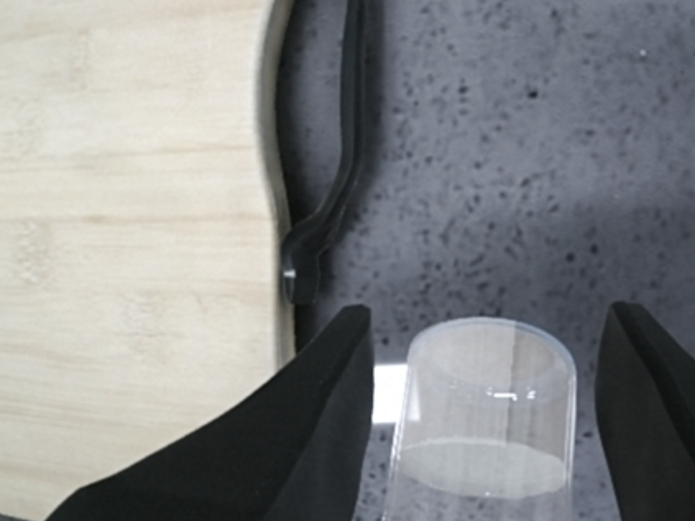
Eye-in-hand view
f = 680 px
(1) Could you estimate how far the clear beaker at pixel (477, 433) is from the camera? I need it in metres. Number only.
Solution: 0.140
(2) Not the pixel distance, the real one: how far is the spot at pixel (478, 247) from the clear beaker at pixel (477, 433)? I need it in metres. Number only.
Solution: 0.067
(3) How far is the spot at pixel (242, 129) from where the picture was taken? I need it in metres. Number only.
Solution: 0.185
